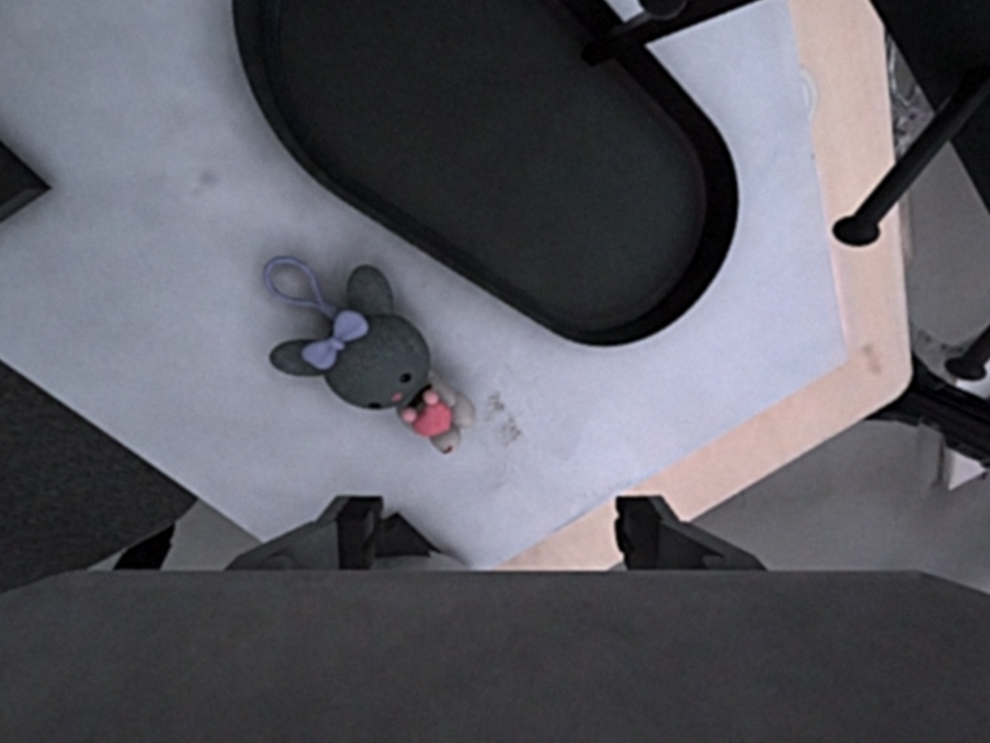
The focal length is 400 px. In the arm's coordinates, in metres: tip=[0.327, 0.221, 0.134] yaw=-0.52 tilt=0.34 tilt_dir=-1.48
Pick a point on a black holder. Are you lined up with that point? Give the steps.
Black holder: at (446, 36)
Going straight down, the gripper lands at: (458, 334)
Error right in the image ≈ 0.002 m
Error up in the image ≈ 0.173 m
Image right, in the arm's axes = (cos(yaw), sin(yaw)) = (cos(-0.52), sin(-0.52)) = (0.868, -0.497)
Image up, in the arm's axes = (-sin(yaw), cos(yaw)) = (0.497, 0.868)
Move = error right × image right + error up × image up = 0.002 × (0.868, -0.497) + 0.173 × (0.497, 0.868) = (0.088, 0.149) m
Goal = tip + move = (0.327, 0.221) + (0.088, 0.149) = (0.415, 0.370) m
Length of the move = √(0.088² + 0.149²) = 0.173 m
Lined up (within 0.02 m)? 0.173 ≥ 0.02, so no
